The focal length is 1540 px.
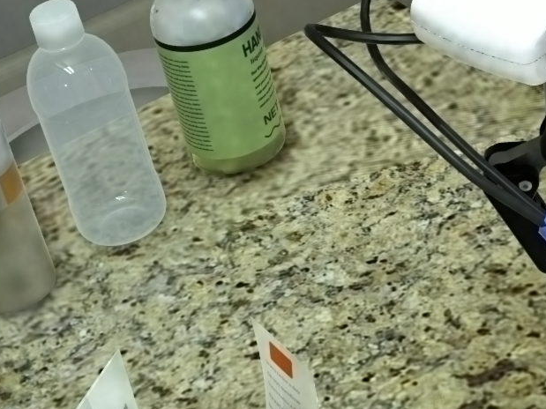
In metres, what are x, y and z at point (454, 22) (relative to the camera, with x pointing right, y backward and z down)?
(0.066, -0.559, -0.066)

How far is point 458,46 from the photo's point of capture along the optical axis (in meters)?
0.560

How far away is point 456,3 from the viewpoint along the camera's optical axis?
0.563 metres

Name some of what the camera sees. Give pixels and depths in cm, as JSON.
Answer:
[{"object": "green soap bottle", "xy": [248, 115], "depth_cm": 99.7}, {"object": "spray bottle", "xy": [3, 219], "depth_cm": 91.7}, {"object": "clear plastic bottle", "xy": [104, 151], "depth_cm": 94.0}]

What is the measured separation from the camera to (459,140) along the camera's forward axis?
591 millimetres

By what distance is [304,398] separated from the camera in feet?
2.191

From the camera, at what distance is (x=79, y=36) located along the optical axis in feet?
3.009

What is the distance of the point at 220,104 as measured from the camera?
987 mm

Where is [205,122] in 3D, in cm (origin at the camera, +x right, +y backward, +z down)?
(-4.3, -99.7, -5.3)

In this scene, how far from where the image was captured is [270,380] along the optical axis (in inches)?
27.40

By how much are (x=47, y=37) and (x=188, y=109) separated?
0.123 meters

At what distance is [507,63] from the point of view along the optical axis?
54.4 cm

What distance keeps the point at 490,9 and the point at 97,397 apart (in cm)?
22.4
